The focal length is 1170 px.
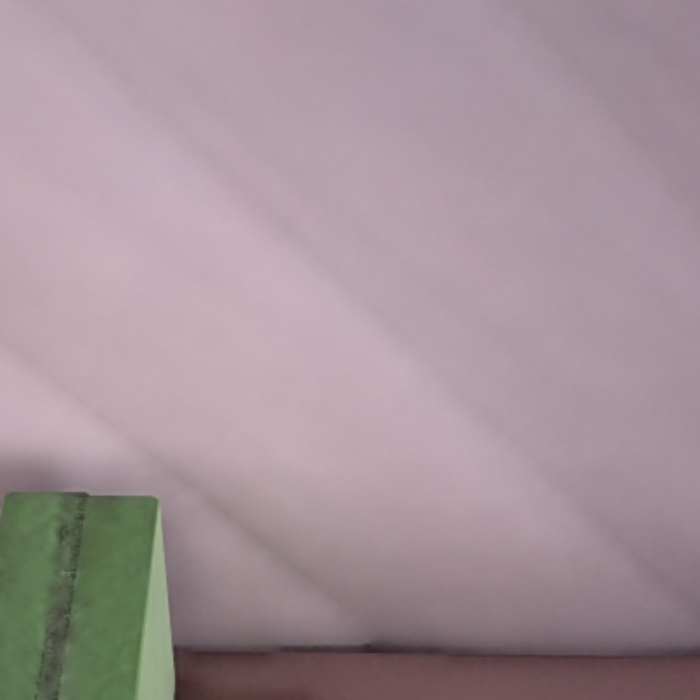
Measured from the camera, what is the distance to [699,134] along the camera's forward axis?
9.3 cm

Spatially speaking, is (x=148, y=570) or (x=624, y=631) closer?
(x=148, y=570)

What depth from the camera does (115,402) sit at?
9.9cm

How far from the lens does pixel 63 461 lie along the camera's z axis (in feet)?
0.330

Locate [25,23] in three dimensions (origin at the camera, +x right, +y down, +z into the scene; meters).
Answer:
(-0.023, -0.023, 0.084)

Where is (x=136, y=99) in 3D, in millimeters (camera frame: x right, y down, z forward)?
(-16, -18, 87)

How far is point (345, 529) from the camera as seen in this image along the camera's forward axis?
0.106 m

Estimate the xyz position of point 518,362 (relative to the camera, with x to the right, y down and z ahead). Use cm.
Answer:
(1.4, 0.1, 10.0)

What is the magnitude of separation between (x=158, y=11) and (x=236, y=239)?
18mm

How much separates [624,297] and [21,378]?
0.050 m

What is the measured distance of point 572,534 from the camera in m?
0.110

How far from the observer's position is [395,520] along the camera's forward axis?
0.349ft

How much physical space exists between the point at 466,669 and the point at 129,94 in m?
0.062

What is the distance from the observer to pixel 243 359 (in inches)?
3.83

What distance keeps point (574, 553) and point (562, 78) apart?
4.4 cm

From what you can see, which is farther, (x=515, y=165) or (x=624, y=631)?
(x=624, y=631)

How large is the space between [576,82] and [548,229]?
0.011 m

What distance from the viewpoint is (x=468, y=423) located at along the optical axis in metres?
0.103

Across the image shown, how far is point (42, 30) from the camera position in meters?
0.084

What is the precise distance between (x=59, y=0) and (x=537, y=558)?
64 millimetres
